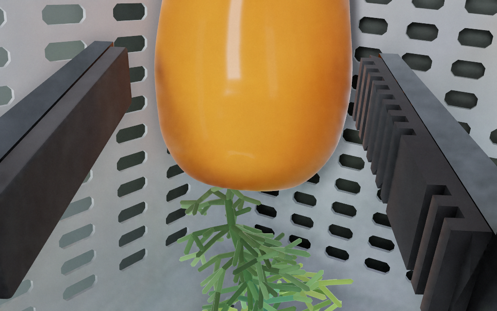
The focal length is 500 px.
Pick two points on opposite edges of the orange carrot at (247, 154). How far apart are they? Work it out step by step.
Physical size: about 3.6 cm
Edge pixels: (171, 155), (331, 154)
Size in the image = sqrt((331 - 171)^2 + (155 - 154)^2) = 160 px
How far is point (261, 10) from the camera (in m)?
0.095
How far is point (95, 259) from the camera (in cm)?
12.3
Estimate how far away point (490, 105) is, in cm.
11.7
